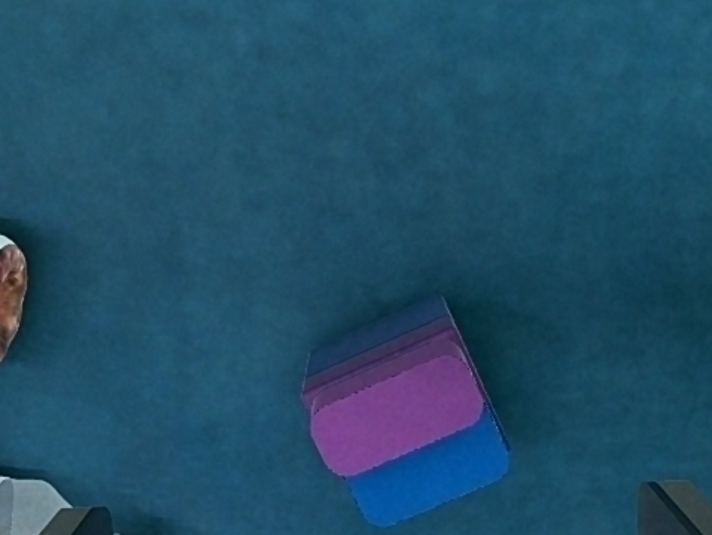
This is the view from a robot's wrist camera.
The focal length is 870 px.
Q1. Checking: how far is the purple block near [374, 431] from my camera right now? [millimeters]
A1. 316mm

Q2. Estimate the true distance between the purple block near [374, 431] and pixel [277, 190]. [millimeters]
A2. 118mm

Q3. How far is pixel [14, 440] from where the picture was taken? [millimeters]
A3. 400mm

Q4. Depth estimate for pixel [215, 339], please. [millimeters]
A4. 390mm

Q5. Estimate the distance between the camera and pixel [358, 206]. [millimeters]
A5. 378mm

Q6. Could you estimate how far pixel [277, 190] is from the camera? [millimeters]
A6. 377mm

